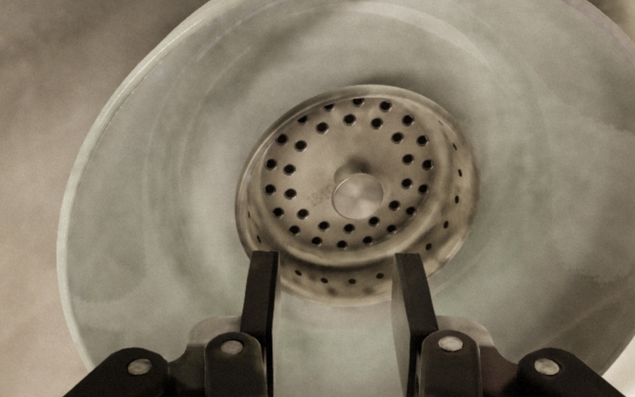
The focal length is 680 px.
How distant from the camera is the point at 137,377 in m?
0.131

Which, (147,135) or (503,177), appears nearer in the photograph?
(147,135)

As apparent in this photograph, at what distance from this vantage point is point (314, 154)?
237 mm

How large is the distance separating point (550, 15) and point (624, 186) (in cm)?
6.3

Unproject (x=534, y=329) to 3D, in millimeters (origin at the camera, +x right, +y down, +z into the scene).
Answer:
(78, 47, 243)

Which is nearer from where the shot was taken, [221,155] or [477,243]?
[221,155]

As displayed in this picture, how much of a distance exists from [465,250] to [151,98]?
0.441ft

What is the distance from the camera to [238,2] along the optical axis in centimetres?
14.6

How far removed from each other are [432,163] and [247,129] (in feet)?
0.222

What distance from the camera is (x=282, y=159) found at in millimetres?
235

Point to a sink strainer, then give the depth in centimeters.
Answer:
[384,154], 24.1 centimeters

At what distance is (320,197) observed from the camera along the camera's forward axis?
24.5 cm

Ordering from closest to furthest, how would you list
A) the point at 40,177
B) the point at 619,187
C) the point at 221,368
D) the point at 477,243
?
1. the point at 221,368
2. the point at 619,187
3. the point at 40,177
4. the point at 477,243

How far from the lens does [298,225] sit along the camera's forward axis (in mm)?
250

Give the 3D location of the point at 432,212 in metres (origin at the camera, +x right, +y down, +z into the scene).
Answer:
(0.042, 0.005, 0.247)

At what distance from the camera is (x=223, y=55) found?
0.709 feet

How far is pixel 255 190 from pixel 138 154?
0.135ft

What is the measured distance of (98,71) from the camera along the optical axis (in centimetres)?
21.8
